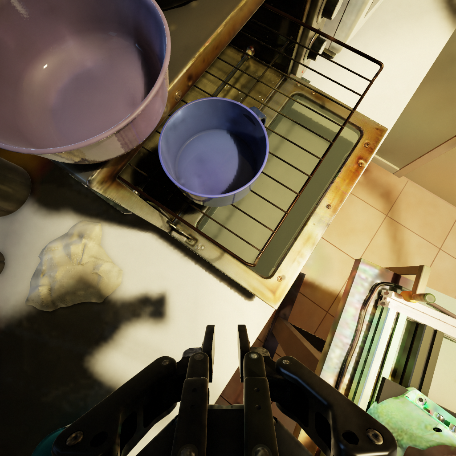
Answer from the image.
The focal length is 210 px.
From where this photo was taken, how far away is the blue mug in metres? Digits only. 0.254
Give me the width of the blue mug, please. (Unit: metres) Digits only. 0.109
